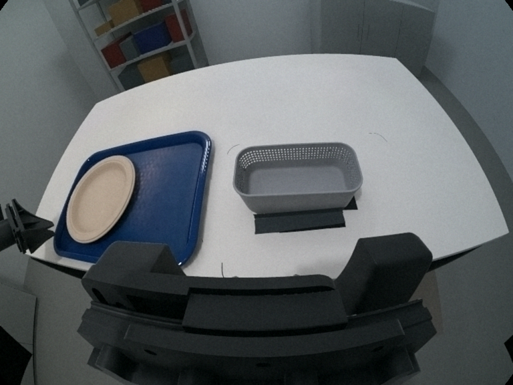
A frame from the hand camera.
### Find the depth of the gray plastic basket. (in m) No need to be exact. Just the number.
0.31

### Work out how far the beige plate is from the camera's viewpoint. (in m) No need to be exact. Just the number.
0.39

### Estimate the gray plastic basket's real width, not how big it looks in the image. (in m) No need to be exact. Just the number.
0.19

